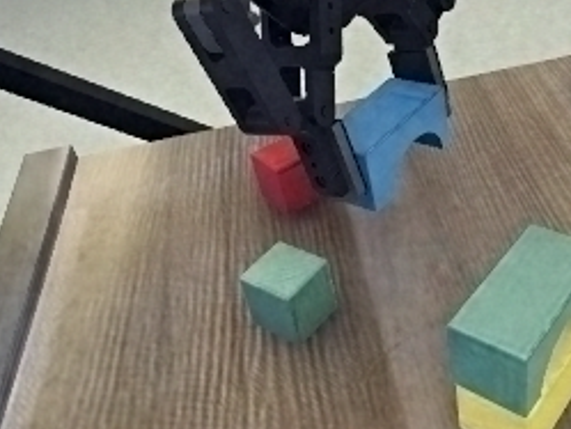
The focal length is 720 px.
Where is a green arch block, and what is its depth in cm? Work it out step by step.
Pixel: (535, 283)
Edge pixels: (479, 282), (559, 335)
Size in pixels = √((559 − 479)² + (335 − 282)²) = 96 px
True size ≈ 3.1 cm
Depth = focal length × true size ÷ size in pixels = 720 × 3.1 ÷ 96 = 23.2 cm
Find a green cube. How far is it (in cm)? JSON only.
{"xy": [299, 290], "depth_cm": 30.9}
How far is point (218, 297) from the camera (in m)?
0.36
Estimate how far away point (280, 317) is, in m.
0.32
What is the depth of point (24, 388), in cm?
33.1
